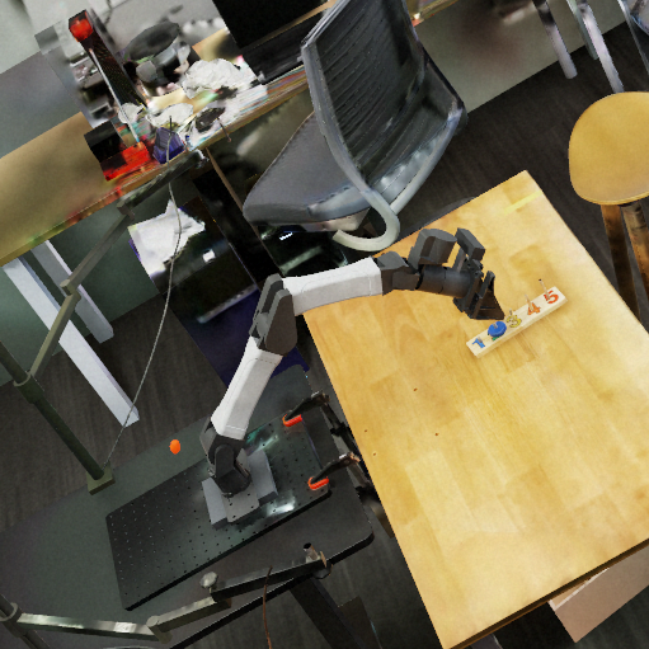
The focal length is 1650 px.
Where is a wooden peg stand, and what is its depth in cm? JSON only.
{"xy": [539, 311], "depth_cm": 331.5}
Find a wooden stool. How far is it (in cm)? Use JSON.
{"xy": [603, 169], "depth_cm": 355.0}
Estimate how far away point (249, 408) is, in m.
3.178
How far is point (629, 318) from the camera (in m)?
3.199
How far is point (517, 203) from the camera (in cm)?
364.9
